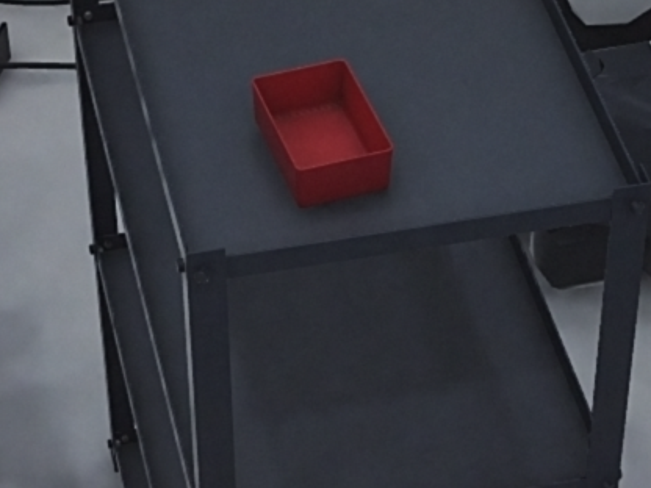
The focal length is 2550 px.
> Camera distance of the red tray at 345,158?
2.15 m
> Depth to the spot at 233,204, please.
2.11 m
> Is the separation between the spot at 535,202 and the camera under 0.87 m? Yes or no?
No
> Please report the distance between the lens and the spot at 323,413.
2.41 m
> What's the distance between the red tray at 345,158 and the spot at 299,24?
0.19 m
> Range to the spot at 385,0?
2.32 m
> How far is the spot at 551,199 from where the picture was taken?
2.11 m
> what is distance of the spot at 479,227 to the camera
2.07 m
